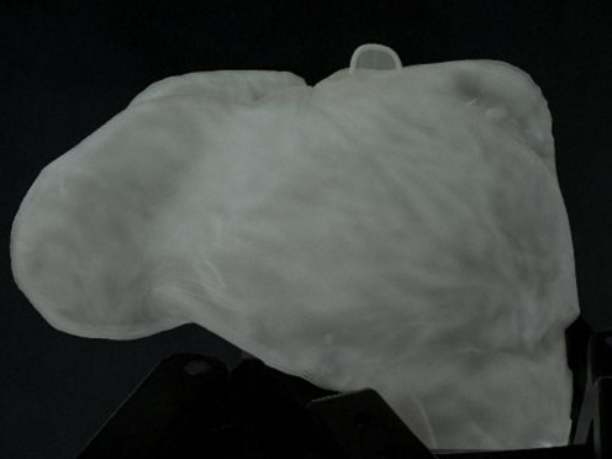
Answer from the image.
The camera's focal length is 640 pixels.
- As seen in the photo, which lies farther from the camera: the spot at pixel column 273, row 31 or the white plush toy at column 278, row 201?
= spot at pixel column 273, row 31
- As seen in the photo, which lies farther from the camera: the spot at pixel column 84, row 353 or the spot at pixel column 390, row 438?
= spot at pixel column 84, row 353
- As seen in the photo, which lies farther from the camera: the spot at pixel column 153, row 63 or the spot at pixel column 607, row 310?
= spot at pixel column 607, row 310
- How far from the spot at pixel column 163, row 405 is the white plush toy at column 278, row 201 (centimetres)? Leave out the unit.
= 3.9
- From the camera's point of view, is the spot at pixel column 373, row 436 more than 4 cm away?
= yes
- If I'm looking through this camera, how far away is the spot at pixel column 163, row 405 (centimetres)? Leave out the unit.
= 10.2
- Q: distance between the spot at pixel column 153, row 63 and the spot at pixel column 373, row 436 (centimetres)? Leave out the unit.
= 13.8
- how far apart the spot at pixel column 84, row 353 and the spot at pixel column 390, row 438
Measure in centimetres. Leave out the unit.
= 15.7
